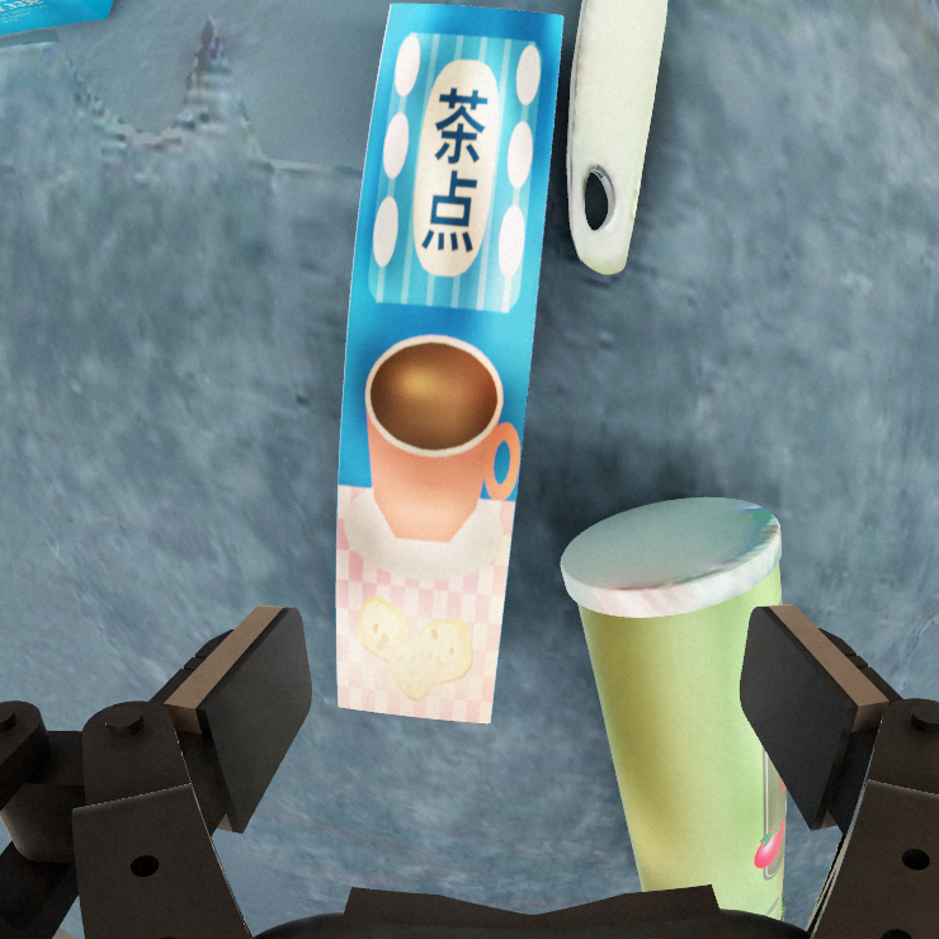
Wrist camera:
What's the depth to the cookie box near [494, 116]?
about 14.9 cm

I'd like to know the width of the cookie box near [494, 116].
about 5.1 cm

